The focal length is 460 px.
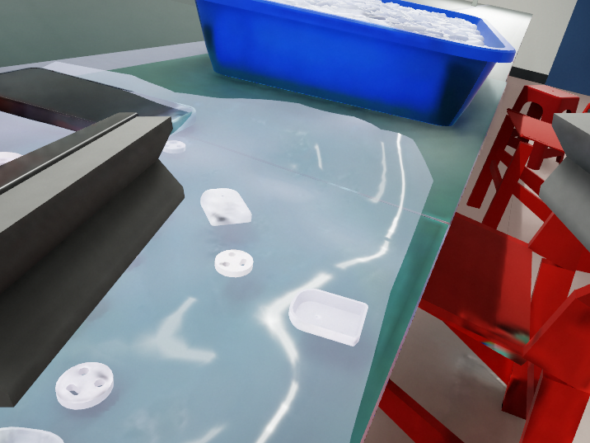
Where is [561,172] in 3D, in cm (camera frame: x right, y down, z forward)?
(5.8, -1.1, 9.5)

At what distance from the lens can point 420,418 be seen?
32.99 inches

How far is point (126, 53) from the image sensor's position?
0.595 metres

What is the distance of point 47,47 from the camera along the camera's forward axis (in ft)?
1.922

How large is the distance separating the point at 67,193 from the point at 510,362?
124.2cm

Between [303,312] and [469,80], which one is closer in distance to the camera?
[303,312]

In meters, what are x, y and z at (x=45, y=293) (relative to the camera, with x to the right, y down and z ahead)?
(-0.033, 0.010, 0.067)

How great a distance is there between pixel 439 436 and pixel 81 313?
0.904 meters

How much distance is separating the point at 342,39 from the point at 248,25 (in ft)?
0.345

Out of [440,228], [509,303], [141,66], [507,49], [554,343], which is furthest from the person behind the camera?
[509,303]

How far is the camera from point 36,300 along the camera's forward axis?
0.215ft

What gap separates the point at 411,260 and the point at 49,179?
23.1 centimetres

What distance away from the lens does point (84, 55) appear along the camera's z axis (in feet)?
1.898

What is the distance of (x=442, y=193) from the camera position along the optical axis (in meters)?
0.362

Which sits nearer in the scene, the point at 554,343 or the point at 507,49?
the point at 507,49

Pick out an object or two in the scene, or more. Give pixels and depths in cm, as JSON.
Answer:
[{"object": "white holed disc", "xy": [96, 393], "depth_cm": 16.7}, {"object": "red chair", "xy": [558, 351], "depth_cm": 66.7}, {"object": "blue tray", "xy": [325, 52], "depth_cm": 49.8}]

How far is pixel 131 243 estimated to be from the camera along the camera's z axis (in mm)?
86

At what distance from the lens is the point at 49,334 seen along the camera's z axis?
0.211ft
